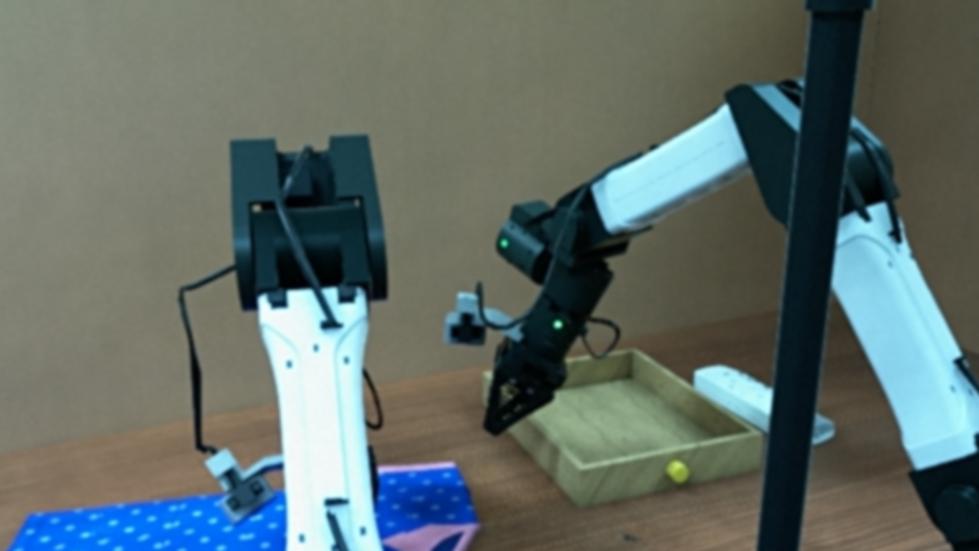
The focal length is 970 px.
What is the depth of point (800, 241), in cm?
49.7
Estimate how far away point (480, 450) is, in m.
1.116
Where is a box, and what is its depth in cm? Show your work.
Pixel: (606, 417)
Opposite edges: (522, 444), (717, 402)
Size in the image = sqrt((717 - 522)**2 + (444 - 402)**2) = 199 px
Actual size ~ 23.0 cm
Depth = focal length * actual size / size in the image = 970 * 23.0 / 199 = 112.1 cm
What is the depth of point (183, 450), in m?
1.125
